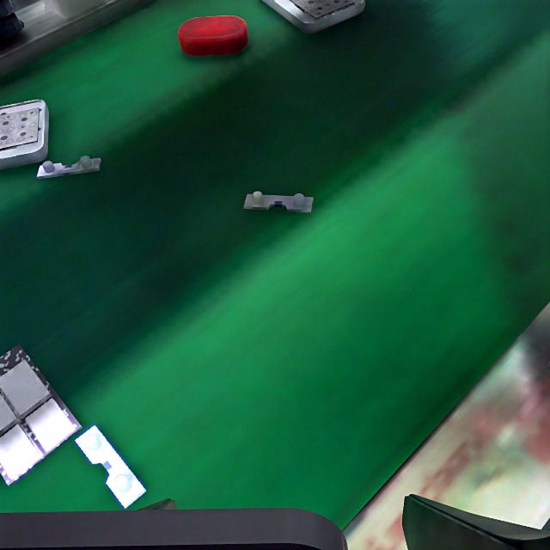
**Question:** The red rounded block at column 212, row 42 is how far from the camera? Reply in plain English.
**Answer:** Looking through the camera, the red rounded block at column 212, row 42 is about 42.6 centimeters away.

**Question:** Which one is less deep in the scene, point column 300, row 448 or the small notched bar at column 298, row 204? Reply in plain English.
**Answer:** From the camera's viewpoint, the closer of point column 300, row 448 and the small notched bar at column 298, row 204 is point column 300, row 448.

**Question:** Is point column 418, row 155 more than 70 centimeters from where the picture was taken?
**Answer:** No.

**Question:** Give the 3D distance separating the white rectangular casing at column 23, row 155 and the small notched bar at column 298, row 204. Reply in plain English.
**Answer:** distance from the white rectangular casing at column 23, row 155 to the small notched bar at column 298, row 204 is roughly 18.8 centimeters

**Question:** Is point column 398, row 210 more distant from the camera than 14 centimeters?
**Answer:** Yes.

